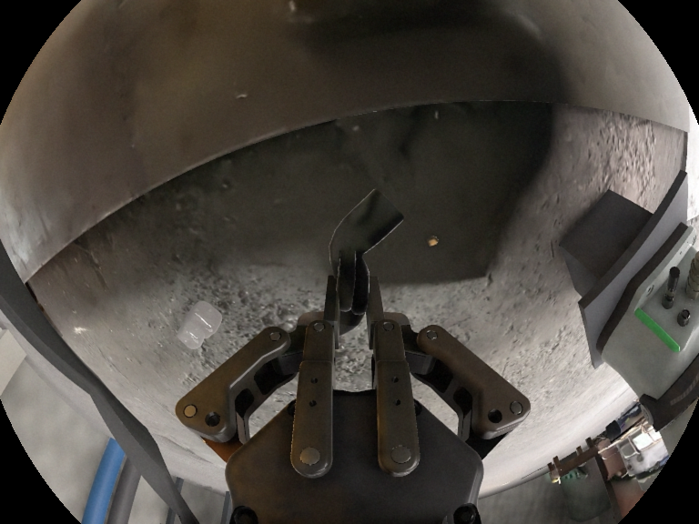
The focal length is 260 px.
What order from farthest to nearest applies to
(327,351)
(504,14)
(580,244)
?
(580,244), (504,14), (327,351)

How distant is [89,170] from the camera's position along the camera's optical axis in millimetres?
199

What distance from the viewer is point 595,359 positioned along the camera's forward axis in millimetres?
238

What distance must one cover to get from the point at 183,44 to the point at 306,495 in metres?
0.329

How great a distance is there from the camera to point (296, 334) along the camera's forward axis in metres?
0.112

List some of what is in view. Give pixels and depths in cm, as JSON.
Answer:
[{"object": "bent dark strip", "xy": [373, 210], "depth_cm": 14.5}]

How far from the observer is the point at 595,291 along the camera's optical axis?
6.81 inches

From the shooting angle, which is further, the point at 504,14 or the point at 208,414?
the point at 504,14

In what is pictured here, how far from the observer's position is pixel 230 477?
5.3 centimetres

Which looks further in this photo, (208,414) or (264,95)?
(264,95)

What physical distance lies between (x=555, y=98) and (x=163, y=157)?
0.420m

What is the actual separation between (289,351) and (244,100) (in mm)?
213

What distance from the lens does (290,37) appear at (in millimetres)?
160

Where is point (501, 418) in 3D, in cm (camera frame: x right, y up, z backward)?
(5.3, -5.5, -6.8)

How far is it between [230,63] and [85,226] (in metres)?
0.318

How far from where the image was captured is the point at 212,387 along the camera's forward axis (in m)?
0.079

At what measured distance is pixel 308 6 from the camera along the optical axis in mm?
144

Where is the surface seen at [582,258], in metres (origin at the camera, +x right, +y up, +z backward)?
(0.303, 0.004, -0.239)
